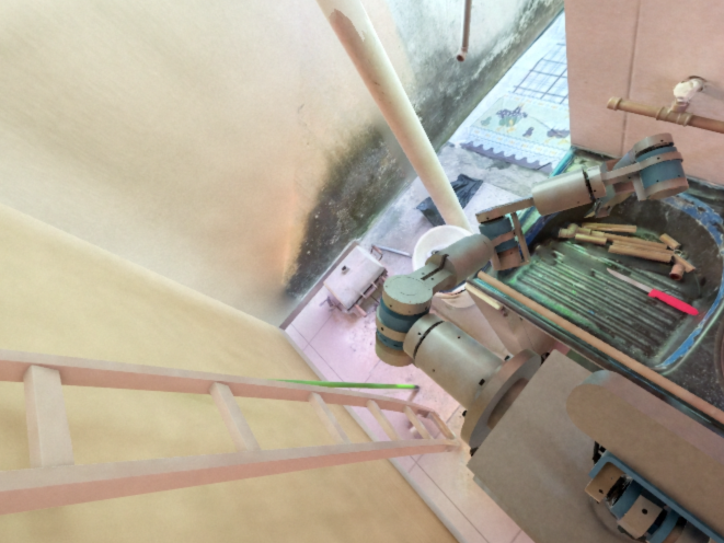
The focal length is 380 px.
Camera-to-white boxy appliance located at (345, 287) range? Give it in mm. 2088 millimetres
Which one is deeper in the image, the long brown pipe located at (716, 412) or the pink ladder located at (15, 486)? The long brown pipe
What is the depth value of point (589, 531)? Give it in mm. 398 millimetres
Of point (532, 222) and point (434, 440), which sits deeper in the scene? Point (434, 440)
